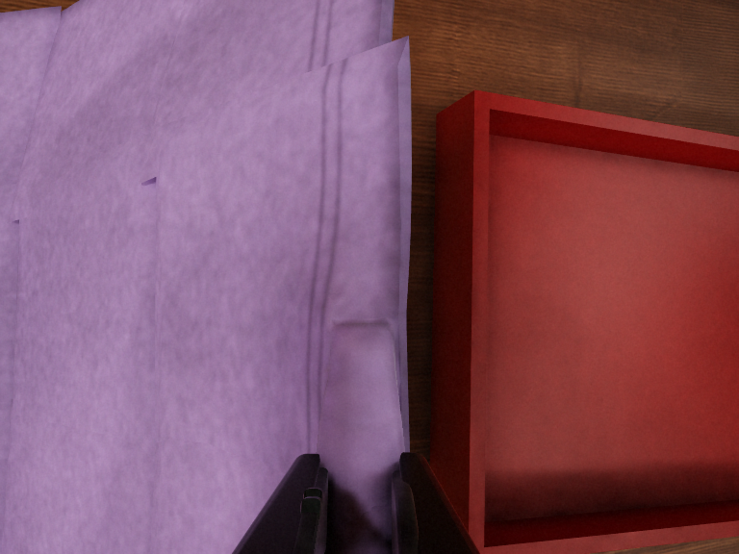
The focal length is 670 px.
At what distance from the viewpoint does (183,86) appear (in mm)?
172

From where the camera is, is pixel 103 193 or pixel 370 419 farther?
pixel 103 193

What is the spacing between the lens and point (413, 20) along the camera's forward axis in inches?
13.66

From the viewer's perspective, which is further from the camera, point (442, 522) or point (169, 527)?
point (169, 527)

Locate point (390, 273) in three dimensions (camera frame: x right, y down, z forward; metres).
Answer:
(0.003, -0.001, 0.112)

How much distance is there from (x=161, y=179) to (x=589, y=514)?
29.7cm

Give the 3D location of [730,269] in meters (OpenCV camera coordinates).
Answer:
(0.221, -0.004, 0.411)

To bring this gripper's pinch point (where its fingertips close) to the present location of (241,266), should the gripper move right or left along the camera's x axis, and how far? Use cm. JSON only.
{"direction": "left", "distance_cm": 2.6}

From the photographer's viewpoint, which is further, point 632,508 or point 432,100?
point 632,508

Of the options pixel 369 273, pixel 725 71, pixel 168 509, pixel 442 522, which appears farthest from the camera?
pixel 725 71

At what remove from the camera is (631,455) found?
0.374 m

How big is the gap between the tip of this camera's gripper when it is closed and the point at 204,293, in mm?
71

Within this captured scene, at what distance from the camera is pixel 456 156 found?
324mm

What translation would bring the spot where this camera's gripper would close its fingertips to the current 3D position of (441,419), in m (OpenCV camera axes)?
(0.036, 0.039, 0.228)

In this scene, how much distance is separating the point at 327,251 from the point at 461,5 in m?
0.281

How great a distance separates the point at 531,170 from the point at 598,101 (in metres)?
0.068

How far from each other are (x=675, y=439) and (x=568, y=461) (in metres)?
0.075

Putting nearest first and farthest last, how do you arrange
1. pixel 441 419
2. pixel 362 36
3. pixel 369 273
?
pixel 369 273
pixel 362 36
pixel 441 419

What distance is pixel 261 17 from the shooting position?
0.160 m

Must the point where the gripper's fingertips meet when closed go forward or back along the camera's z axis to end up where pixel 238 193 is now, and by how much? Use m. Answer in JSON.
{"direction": "forward", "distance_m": 0.050}

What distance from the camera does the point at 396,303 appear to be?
10.8 centimetres

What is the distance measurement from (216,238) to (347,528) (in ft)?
0.275

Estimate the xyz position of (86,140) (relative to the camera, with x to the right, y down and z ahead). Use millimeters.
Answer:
(-85, -41, 202)

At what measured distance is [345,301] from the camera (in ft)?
0.362

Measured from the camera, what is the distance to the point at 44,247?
0.208m

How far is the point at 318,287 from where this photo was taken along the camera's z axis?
0.118 m

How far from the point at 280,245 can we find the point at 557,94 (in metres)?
0.289
